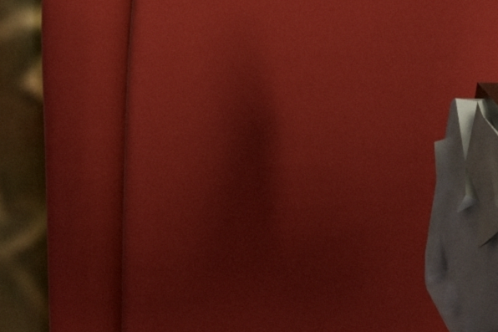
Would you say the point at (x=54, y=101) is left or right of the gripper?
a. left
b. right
a
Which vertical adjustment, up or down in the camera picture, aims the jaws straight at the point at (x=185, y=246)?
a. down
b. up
a
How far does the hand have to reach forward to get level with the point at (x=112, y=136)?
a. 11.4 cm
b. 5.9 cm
b
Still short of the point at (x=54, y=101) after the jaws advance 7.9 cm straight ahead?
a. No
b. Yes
a
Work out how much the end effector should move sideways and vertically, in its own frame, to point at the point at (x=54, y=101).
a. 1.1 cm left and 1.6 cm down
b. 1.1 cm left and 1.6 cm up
a
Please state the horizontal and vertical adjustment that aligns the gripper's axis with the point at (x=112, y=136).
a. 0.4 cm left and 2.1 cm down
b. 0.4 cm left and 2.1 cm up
a
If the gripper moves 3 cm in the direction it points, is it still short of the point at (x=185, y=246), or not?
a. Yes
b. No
a
